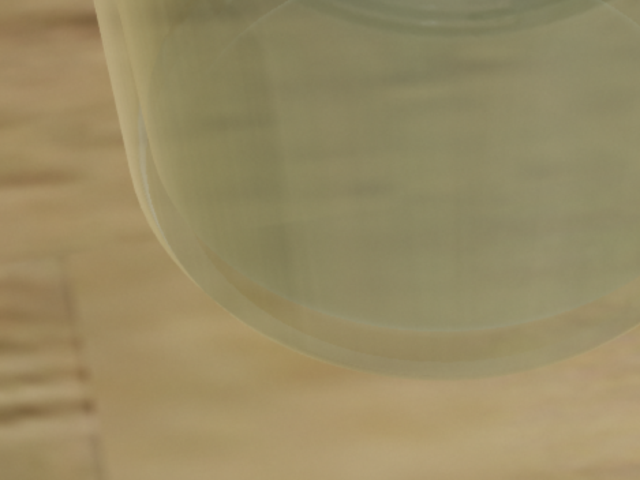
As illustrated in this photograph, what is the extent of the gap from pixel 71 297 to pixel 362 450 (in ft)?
0.131

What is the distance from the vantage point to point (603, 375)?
542mm

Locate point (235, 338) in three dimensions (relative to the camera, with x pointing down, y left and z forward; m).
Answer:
(0.011, 0.010, 0.547)

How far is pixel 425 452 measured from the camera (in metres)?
0.535

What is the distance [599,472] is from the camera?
53.3cm

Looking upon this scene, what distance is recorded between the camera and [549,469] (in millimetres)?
533

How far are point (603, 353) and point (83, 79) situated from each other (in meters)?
0.074

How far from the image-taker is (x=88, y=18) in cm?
57.9

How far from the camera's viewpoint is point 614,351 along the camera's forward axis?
1.785 ft

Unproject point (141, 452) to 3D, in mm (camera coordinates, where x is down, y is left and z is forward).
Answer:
(23, 20, 536)

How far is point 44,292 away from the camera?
0.552m

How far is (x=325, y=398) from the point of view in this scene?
54.1cm

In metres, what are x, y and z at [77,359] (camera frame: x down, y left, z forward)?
(0.013, 0.027, 0.545)

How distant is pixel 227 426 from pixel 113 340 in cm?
1.8

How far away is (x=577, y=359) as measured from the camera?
0.543 metres
